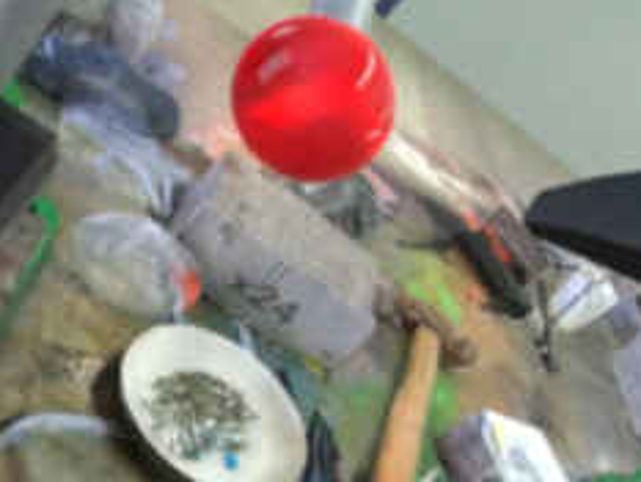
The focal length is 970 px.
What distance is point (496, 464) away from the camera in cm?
67.6

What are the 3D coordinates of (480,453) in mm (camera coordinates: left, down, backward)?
(-117, 155, -687)

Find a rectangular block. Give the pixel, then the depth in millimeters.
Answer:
[463, 461], 696 millimeters

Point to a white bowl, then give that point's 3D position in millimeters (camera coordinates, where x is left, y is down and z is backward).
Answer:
(262, 392), at (34, 95, -607)

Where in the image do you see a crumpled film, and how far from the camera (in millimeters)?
(133,169), 702 millimeters

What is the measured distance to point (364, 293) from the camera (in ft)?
2.237

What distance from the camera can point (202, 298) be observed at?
658 millimetres

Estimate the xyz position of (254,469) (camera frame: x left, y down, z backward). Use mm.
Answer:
(37, 134, -568)

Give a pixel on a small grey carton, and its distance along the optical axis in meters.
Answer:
(298, 298), 0.654 meters

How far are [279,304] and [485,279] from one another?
0.363m

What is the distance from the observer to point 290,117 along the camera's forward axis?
0.198m

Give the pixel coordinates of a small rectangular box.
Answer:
[532,458]

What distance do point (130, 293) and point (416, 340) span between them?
25.8cm

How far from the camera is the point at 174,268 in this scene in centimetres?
62.0

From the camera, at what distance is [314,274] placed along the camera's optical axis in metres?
0.654

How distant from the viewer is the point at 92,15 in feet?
2.444

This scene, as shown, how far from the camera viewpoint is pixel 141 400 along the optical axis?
55.3 cm
